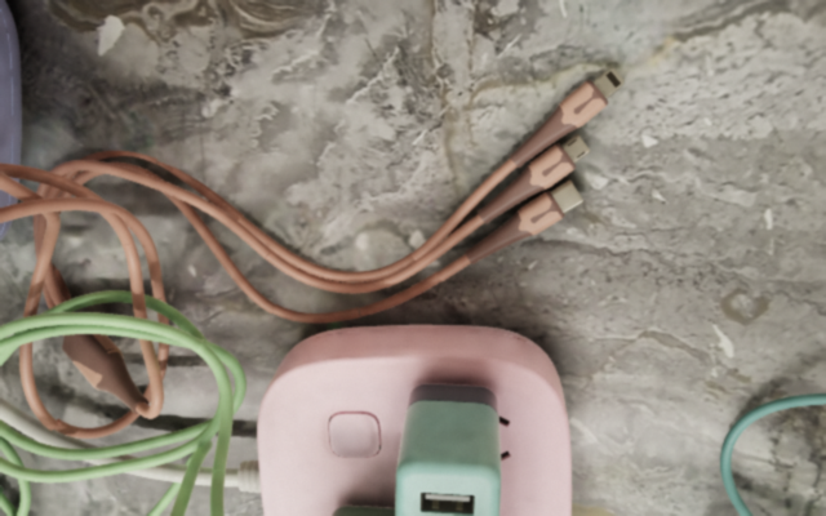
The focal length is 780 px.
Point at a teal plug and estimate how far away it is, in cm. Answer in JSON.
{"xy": [443, 472], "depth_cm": 18.8}
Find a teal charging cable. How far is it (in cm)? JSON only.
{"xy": [735, 497], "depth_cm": 26.0}
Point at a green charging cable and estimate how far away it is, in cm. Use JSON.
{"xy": [186, 337], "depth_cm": 22.1}
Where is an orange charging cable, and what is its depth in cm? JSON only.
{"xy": [65, 181], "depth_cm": 20.4}
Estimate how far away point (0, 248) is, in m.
0.265
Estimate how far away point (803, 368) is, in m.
0.254
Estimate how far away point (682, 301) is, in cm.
25.1
